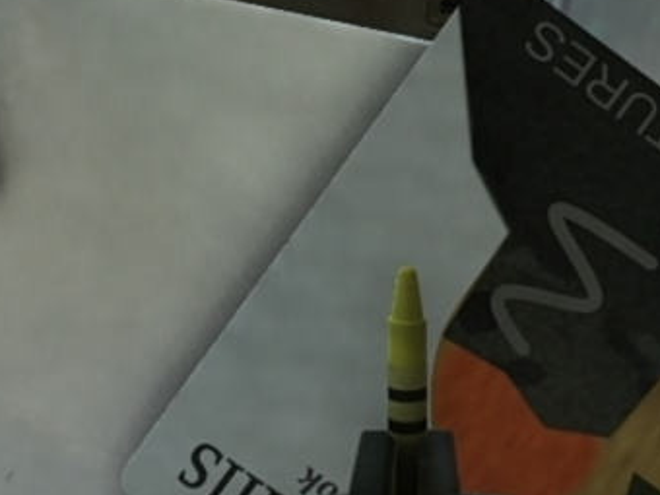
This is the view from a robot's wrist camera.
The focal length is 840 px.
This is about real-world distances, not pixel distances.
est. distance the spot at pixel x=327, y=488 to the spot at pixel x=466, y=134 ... 106 millimetres
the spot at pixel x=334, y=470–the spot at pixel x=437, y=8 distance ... 1126 millimetres
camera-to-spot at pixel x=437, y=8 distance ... 1269 millimetres
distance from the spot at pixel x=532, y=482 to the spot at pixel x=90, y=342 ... 135 millimetres
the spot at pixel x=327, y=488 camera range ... 243 millimetres
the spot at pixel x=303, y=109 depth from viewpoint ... 244 millimetres
